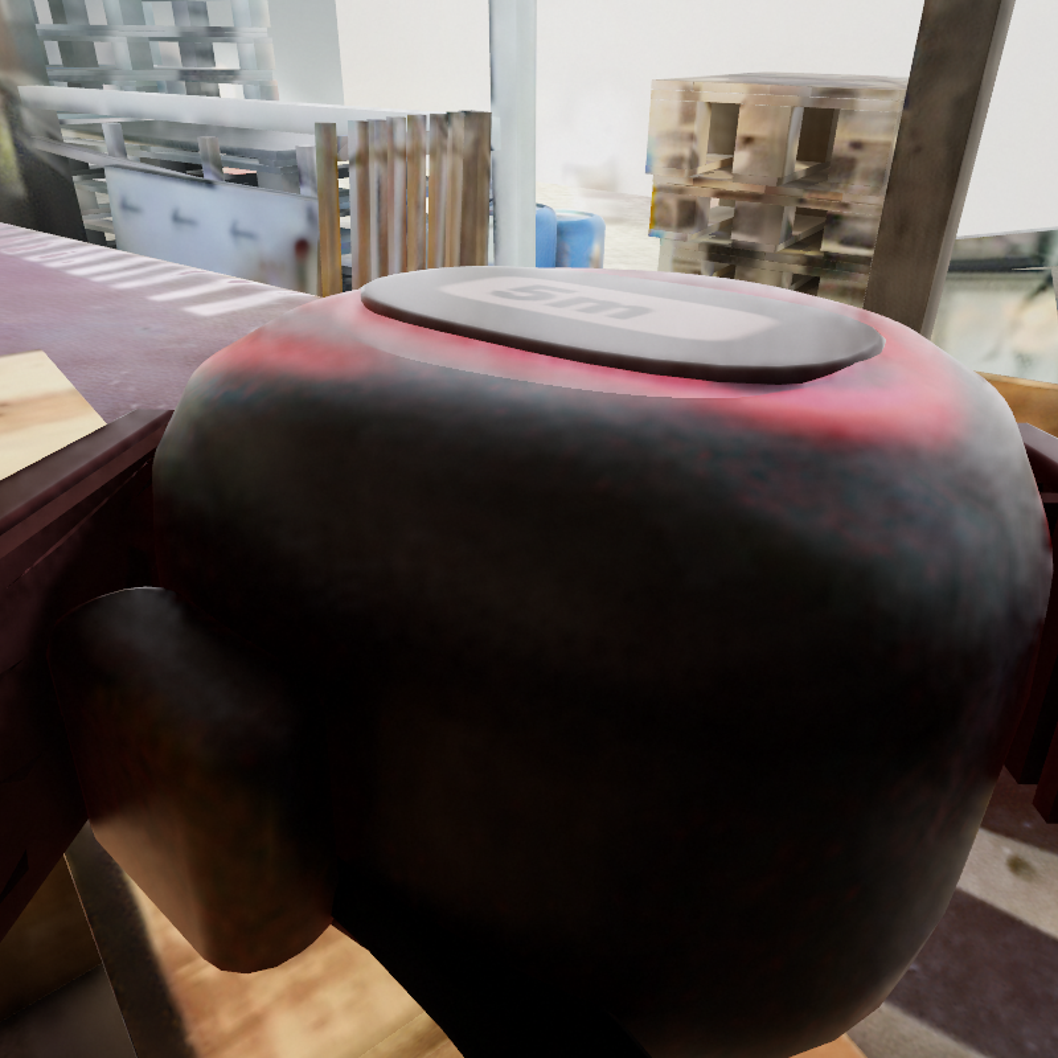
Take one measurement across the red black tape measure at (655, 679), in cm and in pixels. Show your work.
Physical span: about 5.3 cm
Endpoints: (153, 501), (990, 799)
Span in pixels = sqrt((990 - 153)^2 + (799 - 501)^2) = 888 px
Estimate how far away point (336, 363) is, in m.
0.06
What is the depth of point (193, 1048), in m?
0.18
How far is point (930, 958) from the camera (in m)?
0.30
